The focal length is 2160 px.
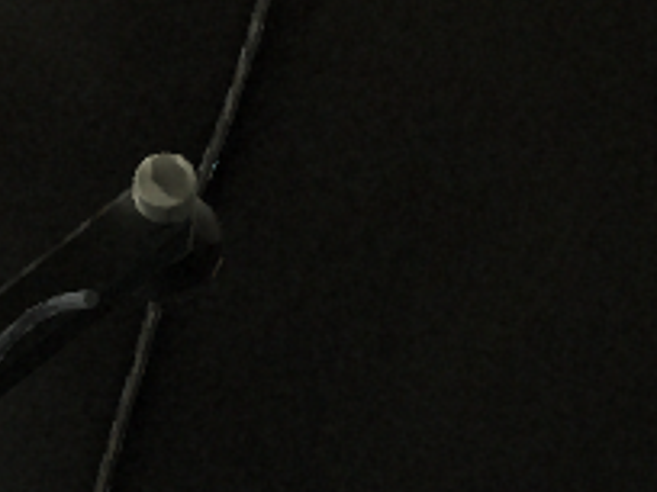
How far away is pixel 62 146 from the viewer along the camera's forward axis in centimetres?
107.6

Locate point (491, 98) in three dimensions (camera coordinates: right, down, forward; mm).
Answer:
(81, -74, 1102)

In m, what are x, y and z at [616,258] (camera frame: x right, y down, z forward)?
(0.138, 0.006, 1.071)

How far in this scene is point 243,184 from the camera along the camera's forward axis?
3.523ft

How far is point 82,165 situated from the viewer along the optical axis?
3.519 ft

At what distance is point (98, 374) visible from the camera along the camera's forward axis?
102.8cm

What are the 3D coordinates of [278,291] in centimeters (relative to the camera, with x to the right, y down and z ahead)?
(-2.4, 2.2, 105.2)

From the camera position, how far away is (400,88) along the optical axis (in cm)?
110.1

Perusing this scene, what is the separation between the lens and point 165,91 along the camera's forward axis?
1.092m

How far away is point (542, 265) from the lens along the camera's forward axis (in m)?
1.067

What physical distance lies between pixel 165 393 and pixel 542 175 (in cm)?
21.9

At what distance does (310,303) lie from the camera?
3.446 feet

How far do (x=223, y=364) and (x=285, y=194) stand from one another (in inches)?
3.76

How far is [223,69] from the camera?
1.100 meters
